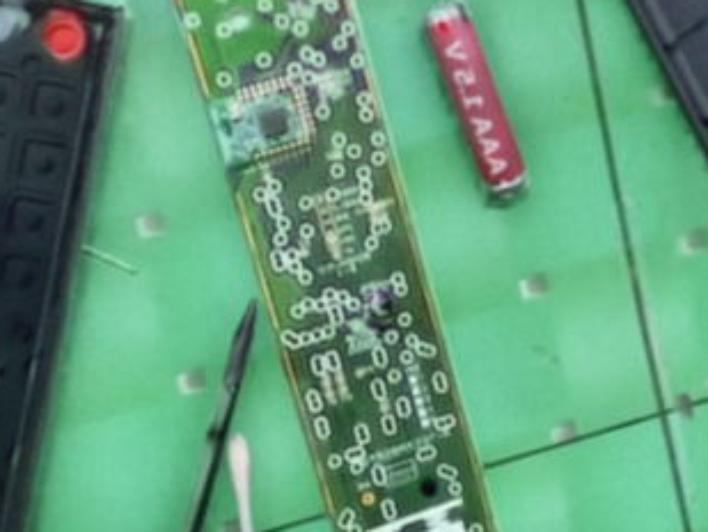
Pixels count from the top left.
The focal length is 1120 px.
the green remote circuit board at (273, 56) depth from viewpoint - 23.7 cm
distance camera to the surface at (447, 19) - 23.4 cm
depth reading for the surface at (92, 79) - 23.2 cm
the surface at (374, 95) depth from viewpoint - 24.2 cm
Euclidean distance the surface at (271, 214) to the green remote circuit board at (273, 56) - 3.4 cm
